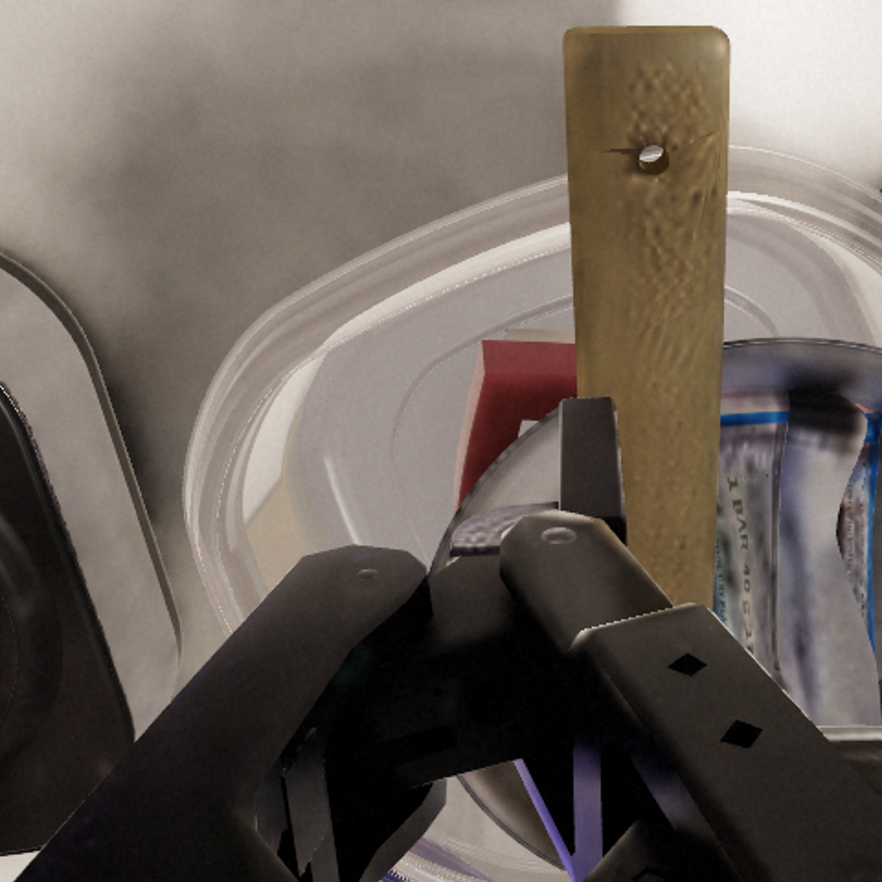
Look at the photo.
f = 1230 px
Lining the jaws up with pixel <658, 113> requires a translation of 1.6 centimetres to the left and 3.9 centimetres up.
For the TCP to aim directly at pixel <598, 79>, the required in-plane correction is 2.5 centimetres to the left and 4.4 centimetres up.
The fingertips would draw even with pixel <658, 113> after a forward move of 3.7 centimetres.
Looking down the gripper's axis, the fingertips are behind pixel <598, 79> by 3.7 centimetres.
